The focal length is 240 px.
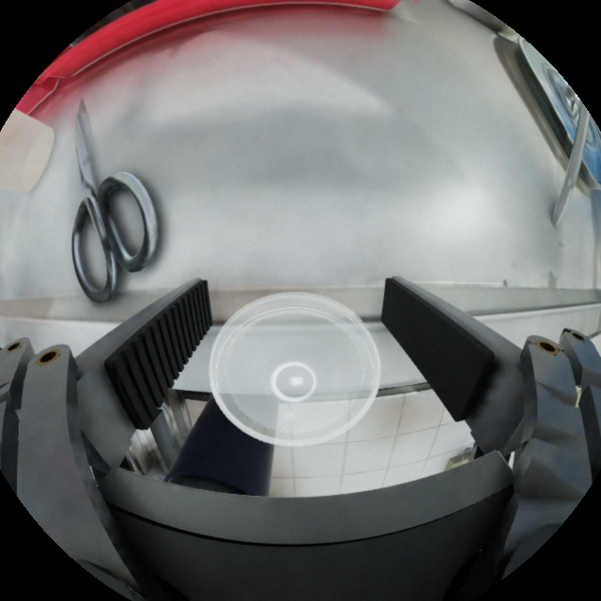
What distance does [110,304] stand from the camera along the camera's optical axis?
11.7 cm

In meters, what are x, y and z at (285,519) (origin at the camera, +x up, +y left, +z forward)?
(-0.019, 0.001, 0.015)

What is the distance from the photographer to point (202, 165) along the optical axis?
112 millimetres

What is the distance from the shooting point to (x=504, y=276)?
12.6cm

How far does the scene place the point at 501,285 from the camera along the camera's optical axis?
127 millimetres

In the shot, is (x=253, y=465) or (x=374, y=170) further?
(x=253, y=465)

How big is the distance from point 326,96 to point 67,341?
0.242 meters

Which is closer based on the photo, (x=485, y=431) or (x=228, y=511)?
(x=228, y=511)

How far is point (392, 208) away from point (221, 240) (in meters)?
0.096

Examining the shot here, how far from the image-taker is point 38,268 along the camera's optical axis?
11.6 cm

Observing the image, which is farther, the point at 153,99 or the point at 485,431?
the point at 153,99

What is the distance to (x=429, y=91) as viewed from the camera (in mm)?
103

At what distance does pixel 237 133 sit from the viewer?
0.109 metres

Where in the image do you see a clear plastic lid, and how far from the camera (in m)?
(293,385), 0.117 m

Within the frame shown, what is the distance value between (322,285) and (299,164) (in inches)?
2.65

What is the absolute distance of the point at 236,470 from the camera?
0.277 m

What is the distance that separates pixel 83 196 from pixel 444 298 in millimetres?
254

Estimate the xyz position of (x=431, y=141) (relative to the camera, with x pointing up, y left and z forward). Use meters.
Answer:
(0.101, -0.083, 0.111)
